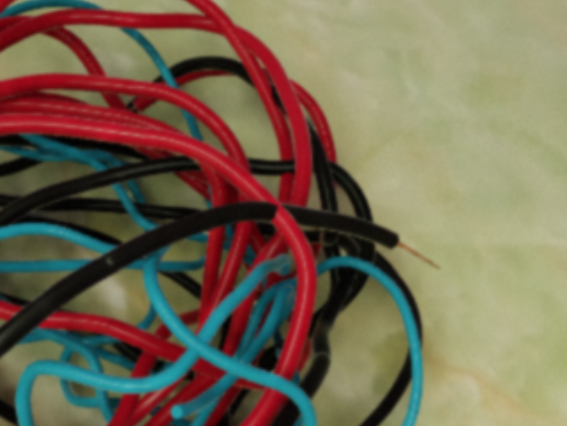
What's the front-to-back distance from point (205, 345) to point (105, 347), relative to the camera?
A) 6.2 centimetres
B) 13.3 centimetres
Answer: A) 6.2 centimetres
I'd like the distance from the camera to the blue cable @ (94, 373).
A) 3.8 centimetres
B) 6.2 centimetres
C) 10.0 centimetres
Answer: C) 10.0 centimetres
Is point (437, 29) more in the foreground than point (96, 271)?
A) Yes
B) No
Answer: B) No
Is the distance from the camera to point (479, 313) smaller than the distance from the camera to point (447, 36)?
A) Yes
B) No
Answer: A) Yes
